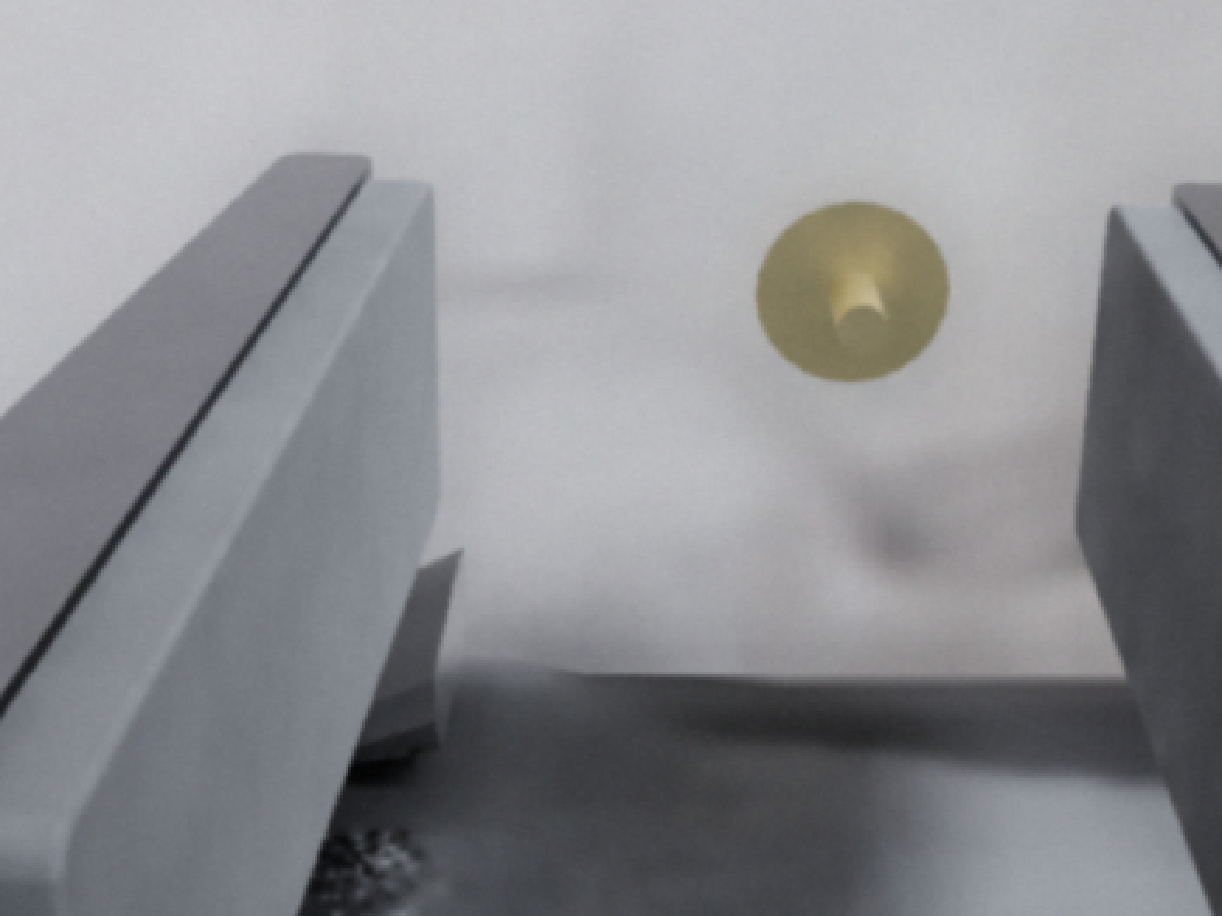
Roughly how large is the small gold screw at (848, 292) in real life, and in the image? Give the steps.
Real size ≈ 1.2 cm
Edges: (755, 292), (949, 292)
Apparent size = 949 - 755 = 194 px
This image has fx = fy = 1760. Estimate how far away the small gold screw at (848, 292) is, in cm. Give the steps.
Depth = focal length * real size / apparent size = 1760 * 1.2 / 194 = 10.9 cm
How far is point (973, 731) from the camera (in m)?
0.101
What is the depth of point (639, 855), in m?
0.094
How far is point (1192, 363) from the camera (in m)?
0.067
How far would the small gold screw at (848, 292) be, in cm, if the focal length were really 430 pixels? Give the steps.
Depth = focal length * real size / apparent size = 430 * 1.2 / 194 = 2.7 cm
